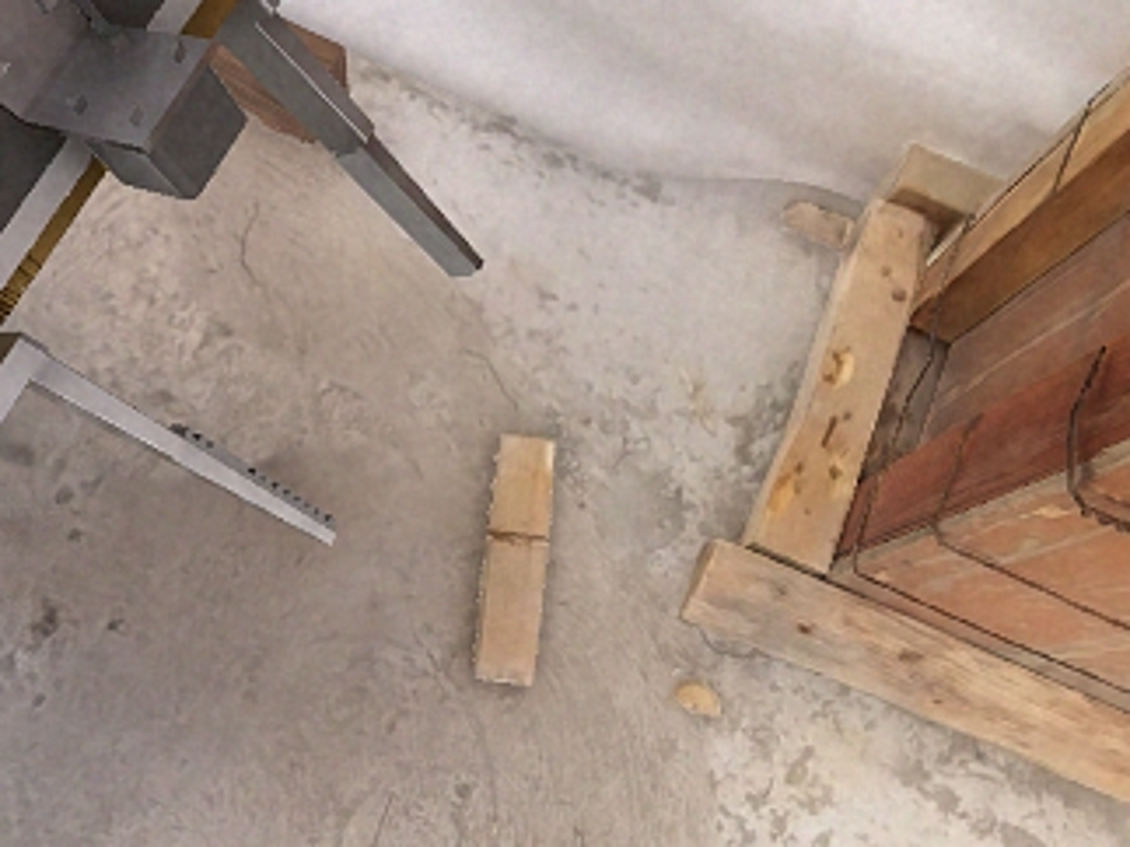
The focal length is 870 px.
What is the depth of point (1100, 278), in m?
0.471
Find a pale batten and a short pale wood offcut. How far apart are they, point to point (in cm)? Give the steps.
Pale batten: at (799, 488), depth ≈ 56.6 cm
Short pale wood offcut: at (505, 610), depth ≈ 55.0 cm
Difference across the image ≈ 20.7 cm
Depth difference = 56.6 - 55.0 = 1.6 cm
Distance = sqrt(difference across the image^2 + depth difference^2) = sqrt(20.7^2 + 1.6^2) = 20.8 cm
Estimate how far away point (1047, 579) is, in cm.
43.8
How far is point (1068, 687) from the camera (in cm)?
55.6
